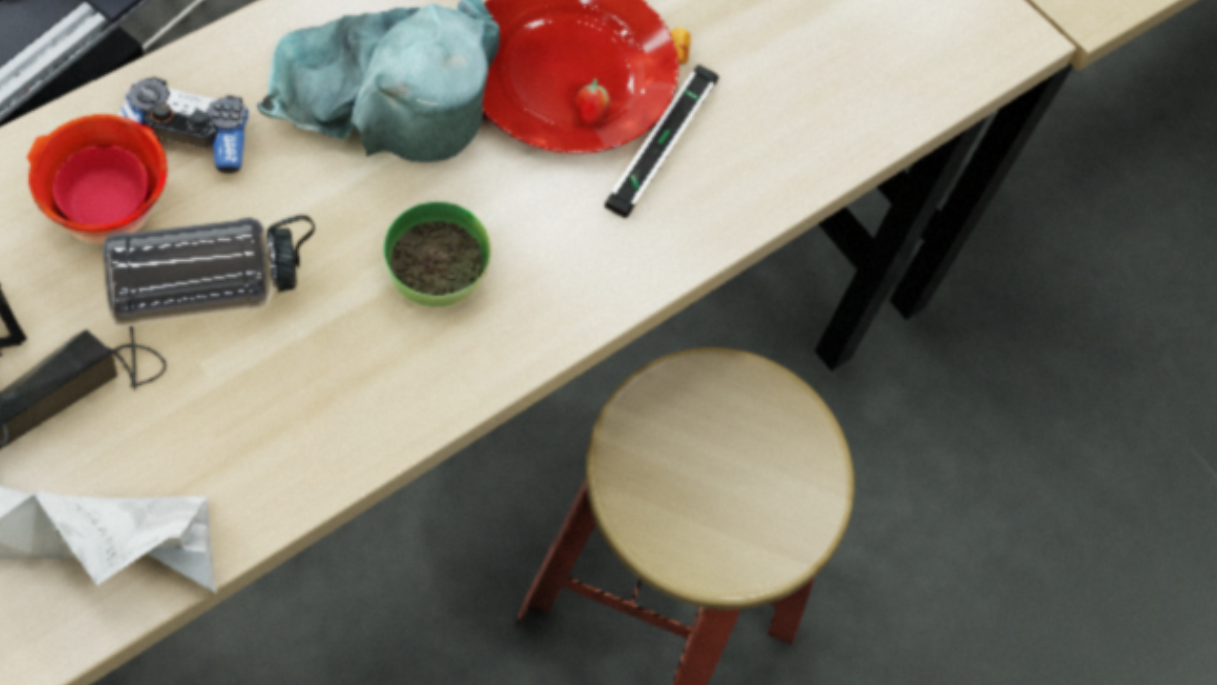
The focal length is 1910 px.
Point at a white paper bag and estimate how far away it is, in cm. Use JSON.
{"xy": [105, 548], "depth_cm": 186.9}
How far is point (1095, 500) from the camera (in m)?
3.13
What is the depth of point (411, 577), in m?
2.93
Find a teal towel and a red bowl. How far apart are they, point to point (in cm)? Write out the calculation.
Teal towel: at (363, 71), depth ≈ 220.6 cm
Red bowl: at (50, 161), depth ≈ 211.8 cm
Offset across the image ≈ 34.7 cm
Depth offset = 220.6 − 211.8 = 8.8 cm
Total distance = √(offset across the image² + depth offset²) = √(34.7² + 8.8²) = 35.8 cm
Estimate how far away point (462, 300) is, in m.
2.13
